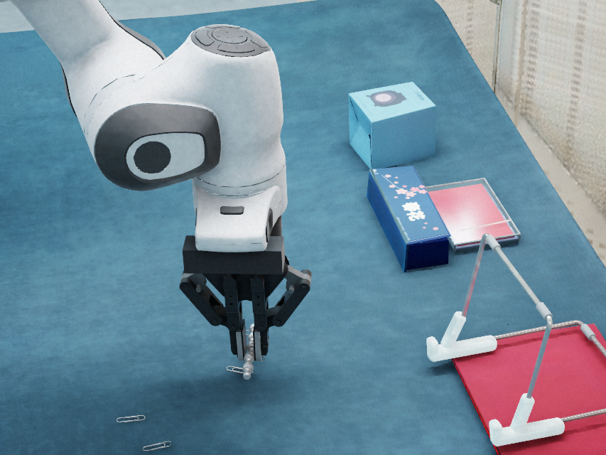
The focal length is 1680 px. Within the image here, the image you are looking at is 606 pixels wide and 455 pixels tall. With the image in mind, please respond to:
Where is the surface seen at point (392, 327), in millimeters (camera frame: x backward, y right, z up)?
(-1753, 93, -104)

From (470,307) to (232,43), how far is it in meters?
0.457

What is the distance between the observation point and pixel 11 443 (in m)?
1.613

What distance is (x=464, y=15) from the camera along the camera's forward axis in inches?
112.86

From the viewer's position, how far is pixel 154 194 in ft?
6.539

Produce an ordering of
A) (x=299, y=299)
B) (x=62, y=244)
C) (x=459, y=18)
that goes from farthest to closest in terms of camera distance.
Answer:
(x=459, y=18) > (x=62, y=244) > (x=299, y=299)

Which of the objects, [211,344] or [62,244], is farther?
[62,244]

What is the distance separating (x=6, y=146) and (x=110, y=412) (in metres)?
0.563

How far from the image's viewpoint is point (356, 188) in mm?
1990

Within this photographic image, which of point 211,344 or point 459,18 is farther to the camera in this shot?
point 459,18

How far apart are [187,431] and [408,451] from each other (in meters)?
0.213

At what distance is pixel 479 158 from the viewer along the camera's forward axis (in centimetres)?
204.1

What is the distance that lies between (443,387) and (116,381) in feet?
1.073

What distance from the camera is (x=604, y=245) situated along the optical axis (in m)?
2.288

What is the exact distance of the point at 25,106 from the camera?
7.182ft

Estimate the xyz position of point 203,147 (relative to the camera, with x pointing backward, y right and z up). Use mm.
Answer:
(-1477, -87, 70)

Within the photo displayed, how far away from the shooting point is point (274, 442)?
1.602 metres
